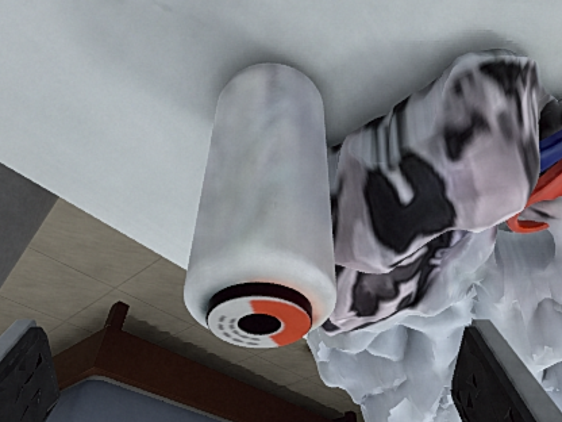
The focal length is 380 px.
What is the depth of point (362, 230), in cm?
15.0
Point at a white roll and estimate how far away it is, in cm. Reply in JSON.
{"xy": [260, 129], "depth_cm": 13.0}
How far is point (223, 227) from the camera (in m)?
0.10
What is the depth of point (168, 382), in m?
1.71
